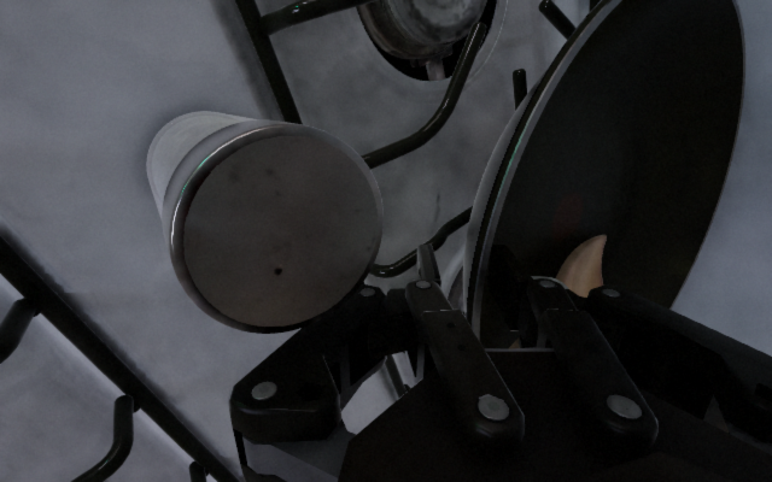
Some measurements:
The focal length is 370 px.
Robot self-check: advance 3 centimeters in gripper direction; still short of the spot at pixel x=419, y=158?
Yes

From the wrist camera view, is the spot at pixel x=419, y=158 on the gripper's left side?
Yes

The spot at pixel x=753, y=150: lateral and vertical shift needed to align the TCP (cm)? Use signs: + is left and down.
-25.9, -3.1

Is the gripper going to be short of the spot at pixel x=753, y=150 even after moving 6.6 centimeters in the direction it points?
Yes

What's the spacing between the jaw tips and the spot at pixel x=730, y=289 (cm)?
36.3

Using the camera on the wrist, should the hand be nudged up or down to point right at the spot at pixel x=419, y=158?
up

